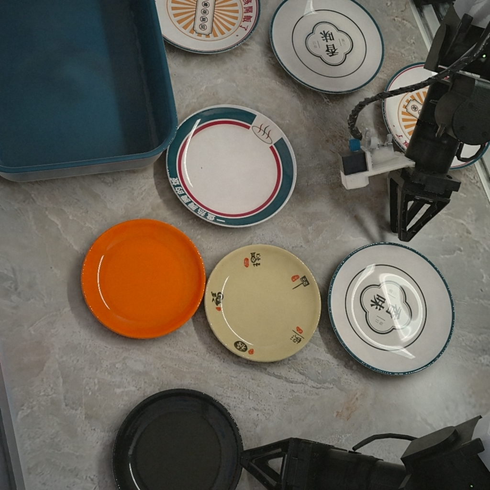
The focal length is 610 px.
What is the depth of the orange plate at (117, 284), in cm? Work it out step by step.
Real span ≈ 15.2 cm
Opposite edges: (81, 278), (205, 278)
Span in the image = 205 − 81 = 124 px
Depth = focal length × real span / span in the image = 610 × 15.2 / 124 = 74.8 cm
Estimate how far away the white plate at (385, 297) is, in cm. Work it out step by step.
Real span ≈ 17.8 cm
Opposite edges: (391, 242), (391, 375)
Span in the image = 375 − 242 = 133 px
Depth = focal length × real span / span in the image = 610 × 17.8 / 133 = 81.6 cm
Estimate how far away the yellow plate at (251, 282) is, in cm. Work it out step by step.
Real span ≈ 15.2 cm
Opposite edges: (220, 260), (304, 345)
Span in the image = √((304 − 220)² + (345 − 260)²) = 120 px
Depth = focal length × real span / span in the image = 610 × 15.2 / 120 = 77.3 cm
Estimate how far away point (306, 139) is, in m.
0.877
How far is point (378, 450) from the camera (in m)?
0.772
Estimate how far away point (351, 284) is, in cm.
82.0
